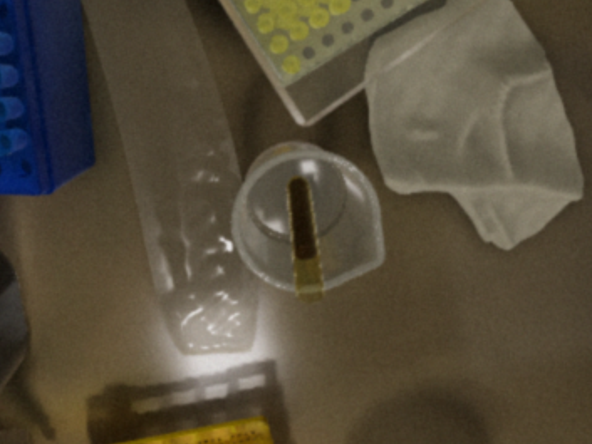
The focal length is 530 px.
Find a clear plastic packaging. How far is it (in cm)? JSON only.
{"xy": [151, 77], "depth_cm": 26.8}
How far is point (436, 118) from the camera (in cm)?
27.0
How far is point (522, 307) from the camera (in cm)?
29.7
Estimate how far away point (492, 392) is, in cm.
30.8
